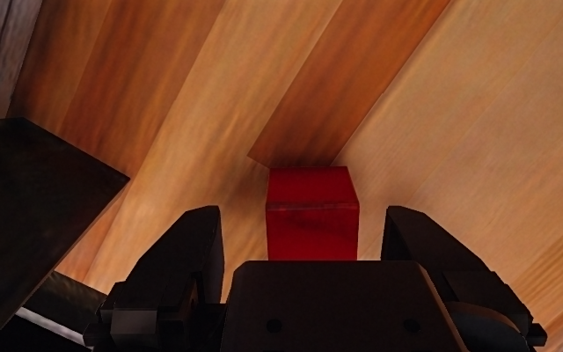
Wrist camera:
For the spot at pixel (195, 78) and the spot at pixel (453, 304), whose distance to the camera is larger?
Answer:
The spot at pixel (195, 78).
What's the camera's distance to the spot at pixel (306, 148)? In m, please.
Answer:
Approximately 0.141 m.
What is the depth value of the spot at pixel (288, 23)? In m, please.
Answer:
Approximately 0.124 m.
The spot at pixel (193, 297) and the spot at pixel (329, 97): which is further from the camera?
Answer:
The spot at pixel (329, 97).
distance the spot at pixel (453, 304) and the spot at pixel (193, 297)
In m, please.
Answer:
Approximately 0.054 m.
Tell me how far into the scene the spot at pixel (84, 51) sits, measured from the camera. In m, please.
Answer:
Approximately 0.129 m.
